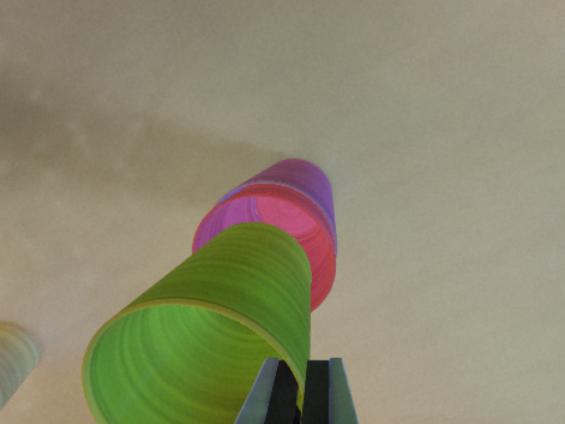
Question: Need depth of the purple plastic cup @ <299, 180> from the camera. Roughly is fine.
Answer: Seen from the camera, the purple plastic cup @ <299, 180> lies at a depth of 24 centimeters.

Question: In the gripper's camera frame: up or down to point at the purple plastic cup @ <299, 180>?
Answer: Per the wrist feed, pointing the jaws at the purple plastic cup @ <299, 180> needs a move up.

